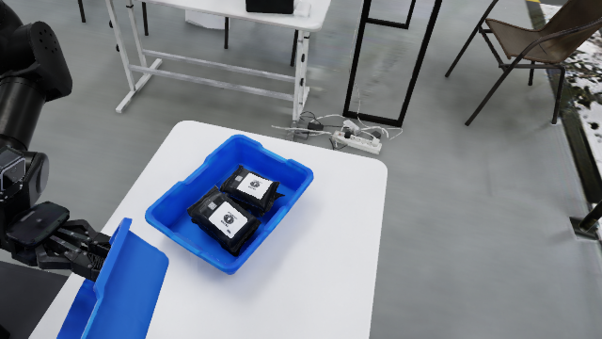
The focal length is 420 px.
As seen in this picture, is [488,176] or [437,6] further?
[488,176]

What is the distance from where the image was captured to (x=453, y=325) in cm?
162.8

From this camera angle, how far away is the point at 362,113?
2408 mm

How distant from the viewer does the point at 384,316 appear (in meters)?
1.63

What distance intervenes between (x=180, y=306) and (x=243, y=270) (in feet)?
0.46

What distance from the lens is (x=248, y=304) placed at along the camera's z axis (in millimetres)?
828

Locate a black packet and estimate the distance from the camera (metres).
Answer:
(216,210), 0.884 metres

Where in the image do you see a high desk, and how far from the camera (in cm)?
(413, 79), 215.3 cm

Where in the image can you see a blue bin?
[120, 273]

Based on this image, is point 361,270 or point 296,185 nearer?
point 361,270

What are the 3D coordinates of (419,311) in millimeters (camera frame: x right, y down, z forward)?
(465, 558, 1657)

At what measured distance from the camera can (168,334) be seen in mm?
778

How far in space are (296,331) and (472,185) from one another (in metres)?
1.61

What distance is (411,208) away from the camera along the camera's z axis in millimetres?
2002

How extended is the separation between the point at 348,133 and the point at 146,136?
41.97 inches

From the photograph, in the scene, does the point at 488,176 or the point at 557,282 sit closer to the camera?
the point at 557,282

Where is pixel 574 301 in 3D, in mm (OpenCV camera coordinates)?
(1124, 544, 1731)

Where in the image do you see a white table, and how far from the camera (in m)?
(318, 6), 1.803 m

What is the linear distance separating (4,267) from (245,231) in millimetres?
999

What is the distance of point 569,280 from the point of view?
1.80m

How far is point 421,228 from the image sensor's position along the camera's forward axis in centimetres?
192.9

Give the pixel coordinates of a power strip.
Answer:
(352,139)
